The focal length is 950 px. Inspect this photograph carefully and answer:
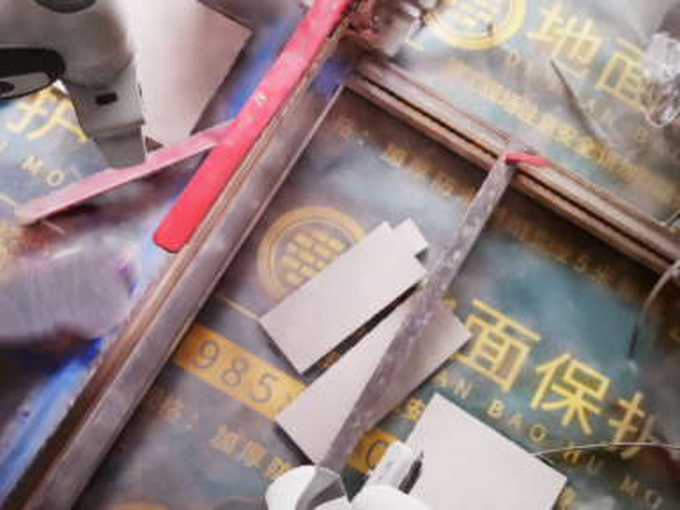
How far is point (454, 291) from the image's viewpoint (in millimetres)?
1413

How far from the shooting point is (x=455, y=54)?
1.478 meters

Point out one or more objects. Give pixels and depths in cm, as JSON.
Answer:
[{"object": "crumpled transparent wrap", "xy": [670, 68], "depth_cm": 147.6}, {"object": "small grey tile offcut", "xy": [411, 243], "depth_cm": 141.1}]

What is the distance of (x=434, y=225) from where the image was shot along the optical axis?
1.429 meters

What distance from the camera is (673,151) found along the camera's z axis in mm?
1481

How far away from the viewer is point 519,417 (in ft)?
4.533

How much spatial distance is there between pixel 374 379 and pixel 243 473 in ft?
0.748

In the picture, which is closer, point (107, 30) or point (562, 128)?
point (107, 30)

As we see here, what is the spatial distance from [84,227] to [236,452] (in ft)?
1.285

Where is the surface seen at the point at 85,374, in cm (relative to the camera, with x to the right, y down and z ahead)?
(-35.7, 16.8, 134.8)

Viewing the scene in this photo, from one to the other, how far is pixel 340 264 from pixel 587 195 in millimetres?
385

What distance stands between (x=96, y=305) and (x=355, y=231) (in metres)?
0.389

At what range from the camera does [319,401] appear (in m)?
1.356

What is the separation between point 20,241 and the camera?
1.378 m

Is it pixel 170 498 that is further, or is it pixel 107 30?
pixel 170 498

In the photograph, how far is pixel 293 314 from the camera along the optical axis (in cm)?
137.5

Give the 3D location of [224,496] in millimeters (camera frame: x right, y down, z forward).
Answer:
(-161, 337, 1329)
